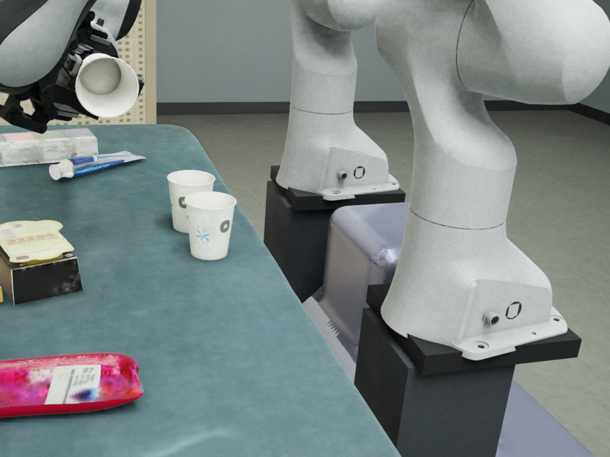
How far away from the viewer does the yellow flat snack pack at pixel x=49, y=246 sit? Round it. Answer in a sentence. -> The yellow flat snack pack at pixel x=49, y=246 lies at roughly 89cm from the camera.
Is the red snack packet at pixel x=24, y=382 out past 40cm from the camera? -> yep
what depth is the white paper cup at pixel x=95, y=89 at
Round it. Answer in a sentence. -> The camera's distance to the white paper cup at pixel x=95, y=89 comes out to 92cm.
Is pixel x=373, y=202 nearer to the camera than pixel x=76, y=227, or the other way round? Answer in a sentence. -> When pixel x=76, y=227 and pixel x=373, y=202 are compared by distance to the camera, the closer is pixel x=76, y=227.
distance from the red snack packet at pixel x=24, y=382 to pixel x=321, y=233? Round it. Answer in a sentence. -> The red snack packet at pixel x=24, y=382 and pixel x=321, y=233 are 70cm apart.
